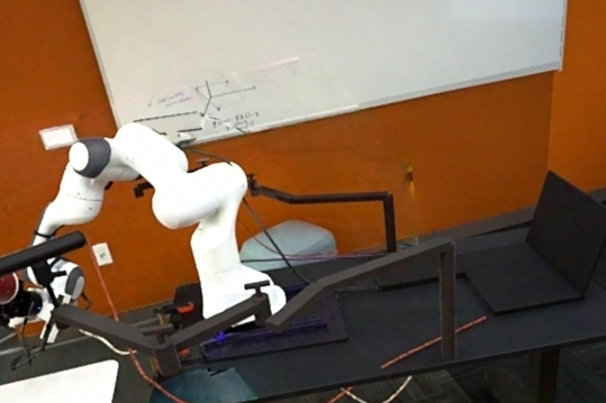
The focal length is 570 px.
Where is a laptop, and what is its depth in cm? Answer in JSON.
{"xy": [562, 244], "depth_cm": 160.0}
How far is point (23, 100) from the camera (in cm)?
254.8
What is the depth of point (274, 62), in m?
2.794
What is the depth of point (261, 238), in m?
2.908
